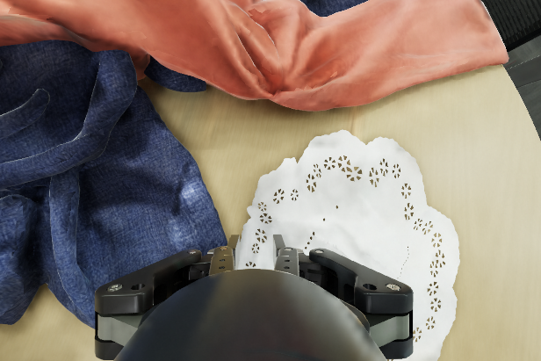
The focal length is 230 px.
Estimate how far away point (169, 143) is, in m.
0.216
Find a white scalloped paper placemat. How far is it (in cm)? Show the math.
Position in the image: (351, 227)
Edge pixels: (270, 172), (456, 304)
Span in pixels = √((456 - 270)² + (304 - 172)²) = 228 px
True span ≈ 22.5 cm
Depth = focal length · true span / span in pixels = 230 · 22.5 / 228 = 22.7 cm
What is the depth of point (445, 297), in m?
0.227
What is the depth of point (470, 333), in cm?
23.0
